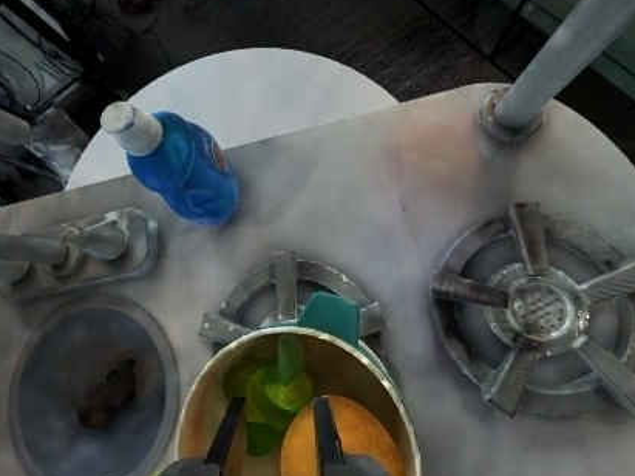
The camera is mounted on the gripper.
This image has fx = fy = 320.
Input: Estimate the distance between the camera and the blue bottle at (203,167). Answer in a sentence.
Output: The picture puts the blue bottle at (203,167) at a depth of 20.5 cm.
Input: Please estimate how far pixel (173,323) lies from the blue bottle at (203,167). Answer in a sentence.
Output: Between pixel (173,323) and the blue bottle at (203,167), the distance is 14.3 cm.
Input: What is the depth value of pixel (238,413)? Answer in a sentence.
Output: Relative to the camera, pixel (238,413) sits at a depth of 11.8 cm.
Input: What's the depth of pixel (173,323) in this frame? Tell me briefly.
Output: The picture puts pixel (173,323) at a depth of 27.1 cm.
